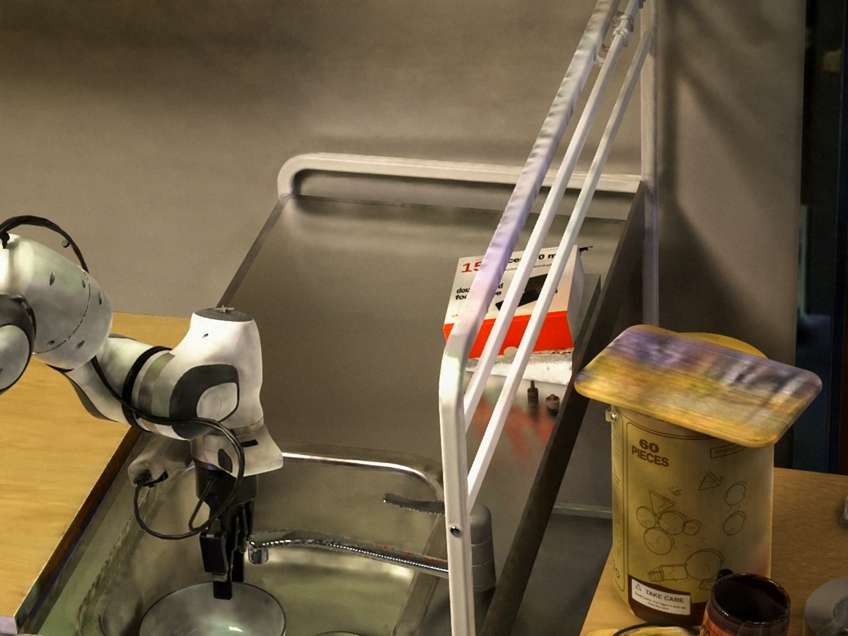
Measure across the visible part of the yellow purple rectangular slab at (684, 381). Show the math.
Actual span ≈ 24.1 cm
Edges: (596, 356), (800, 415)
Span in the image = √((800 − 596)² + (415 − 356)²) = 212 px
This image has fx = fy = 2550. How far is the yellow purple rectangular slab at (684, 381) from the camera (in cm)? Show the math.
Distance = focal length × actual span / span in the image = 2550 × 24.1 / 212 = 289.9 cm
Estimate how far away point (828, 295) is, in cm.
365.6
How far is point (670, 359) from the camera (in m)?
2.78
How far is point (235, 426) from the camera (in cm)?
298.6
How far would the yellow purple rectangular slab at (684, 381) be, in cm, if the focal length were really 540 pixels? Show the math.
Distance = focal length × actual span / span in the image = 540 × 24.1 / 212 = 61.4 cm
